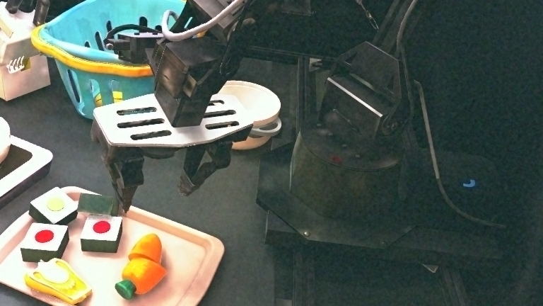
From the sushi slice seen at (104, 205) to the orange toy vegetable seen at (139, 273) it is 4.0 in.
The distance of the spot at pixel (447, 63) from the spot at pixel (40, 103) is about 24.3 in.
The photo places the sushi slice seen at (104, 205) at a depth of 22.3 in.
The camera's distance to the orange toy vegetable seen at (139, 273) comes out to 19.7 in.
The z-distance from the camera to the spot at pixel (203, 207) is 25.2 in.
